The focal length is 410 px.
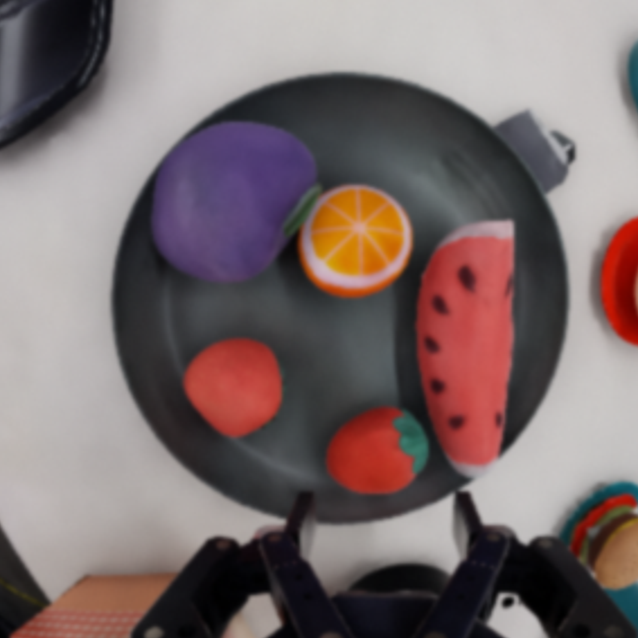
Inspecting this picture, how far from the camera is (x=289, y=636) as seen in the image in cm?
8.6

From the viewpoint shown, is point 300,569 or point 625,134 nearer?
point 300,569

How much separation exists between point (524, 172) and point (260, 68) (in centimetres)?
15.9

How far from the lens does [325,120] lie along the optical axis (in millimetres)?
210

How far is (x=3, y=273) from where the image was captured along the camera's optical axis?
23.4cm

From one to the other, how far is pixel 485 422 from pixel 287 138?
166 millimetres

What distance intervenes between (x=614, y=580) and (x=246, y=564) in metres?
0.285

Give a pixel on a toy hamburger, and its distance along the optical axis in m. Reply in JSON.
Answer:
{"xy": [609, 546], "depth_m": 0.217}

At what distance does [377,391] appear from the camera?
24.2cm

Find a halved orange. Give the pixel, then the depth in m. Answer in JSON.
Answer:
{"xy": [339, 231], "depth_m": 0.186}

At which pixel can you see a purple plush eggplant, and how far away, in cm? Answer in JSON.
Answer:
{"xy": [201, 190], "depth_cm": 15.9}

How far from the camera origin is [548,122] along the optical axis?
0.217 meters

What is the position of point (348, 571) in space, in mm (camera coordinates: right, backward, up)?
(17, -275, -192)

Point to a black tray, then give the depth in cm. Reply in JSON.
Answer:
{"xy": [50, 80], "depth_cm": 20.9}

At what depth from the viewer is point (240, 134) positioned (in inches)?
6.59

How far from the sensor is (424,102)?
191 mm

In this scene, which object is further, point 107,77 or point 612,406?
point 612,406

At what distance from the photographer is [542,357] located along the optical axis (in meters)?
0.217

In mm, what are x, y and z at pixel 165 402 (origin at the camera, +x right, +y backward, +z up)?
(-90, -227, -45)

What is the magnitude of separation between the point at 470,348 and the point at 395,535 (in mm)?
166

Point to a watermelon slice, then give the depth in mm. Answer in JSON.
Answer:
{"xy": [463, 287], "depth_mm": 183}
